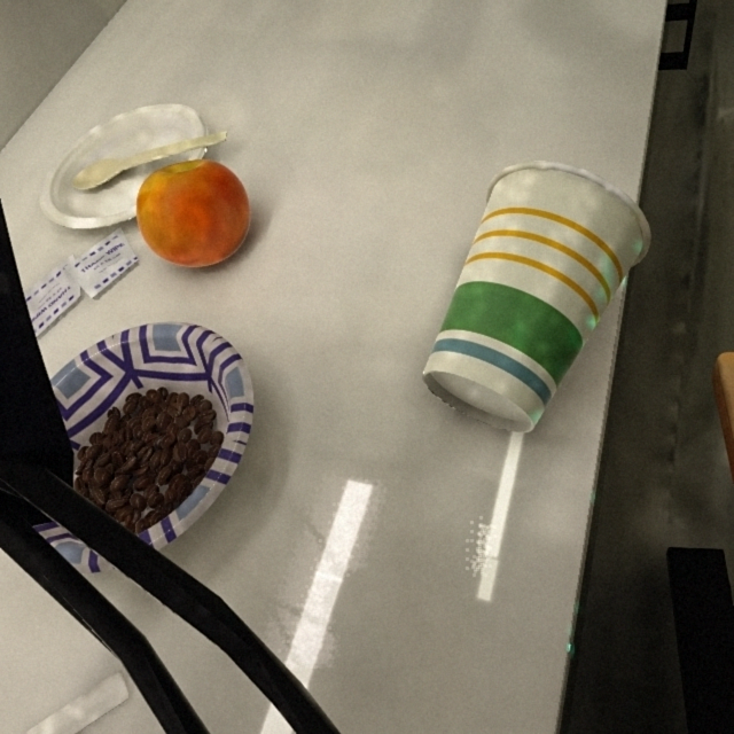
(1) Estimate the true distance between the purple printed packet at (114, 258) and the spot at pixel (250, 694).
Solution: approximately 33.7 cm
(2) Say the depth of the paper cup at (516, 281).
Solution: approximately 30.1 cm
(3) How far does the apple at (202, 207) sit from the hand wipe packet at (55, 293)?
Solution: approximately 15.1 cm
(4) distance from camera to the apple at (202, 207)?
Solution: approximately 42.8 cm
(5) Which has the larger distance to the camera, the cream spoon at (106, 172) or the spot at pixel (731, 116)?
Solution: the spot at pixel (731, 116)
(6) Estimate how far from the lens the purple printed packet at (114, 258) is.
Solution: approximately 49.9 cm
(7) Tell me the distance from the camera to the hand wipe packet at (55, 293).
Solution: approximately 49.3 cm
